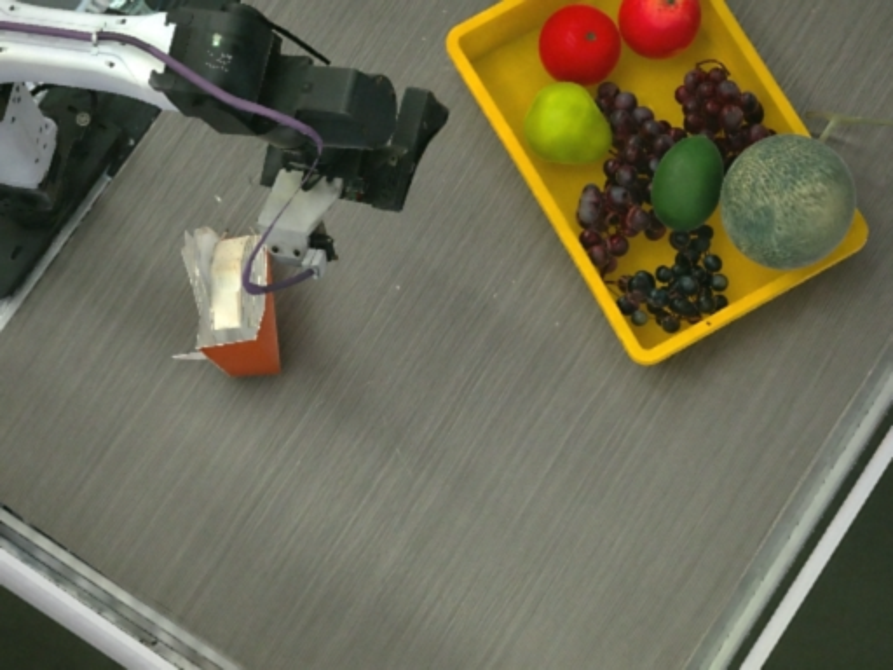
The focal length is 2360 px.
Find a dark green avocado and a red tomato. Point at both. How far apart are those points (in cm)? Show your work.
Dark green avocado: at (684, 185), depth ≈ 214.0 cm
Red tomato: at (593, 37), depth ≈ 220.5 cm
Difference in the image plane ≈ 16.2 cm
Depth difference = 220.5 − 214.0 = 6.5 cm
Distance = √(difference in the image plane² + depth difference²) = √(16.2² + 6.5²) = 17.5 cm
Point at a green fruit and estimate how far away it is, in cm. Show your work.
Pixel: (581, 128)
Edges: (551, 83), (576, 163)
Span in the image = √((576 − 551)² + (163 − 83)²) = 84 px
Physical span ≈ 7.8 cm
Distance from the camera = focal length × physical span / span in the image = 2360 × 7.8 / 84 = 219.1 cm
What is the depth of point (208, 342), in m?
2.137
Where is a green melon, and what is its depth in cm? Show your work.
Pixel: (797, 205)
Edges: (738, 157), (856, 205)
Span in the image = √((856 − 738)² + (205 − 157)²) = 127 px
Physical span ≈ 11.3 cm
Distance from the camera = focal length × physical span / span in the image = 2360 × 11.3 / 127 = 210.0 cm
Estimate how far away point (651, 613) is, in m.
2.138
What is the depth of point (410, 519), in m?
2.172
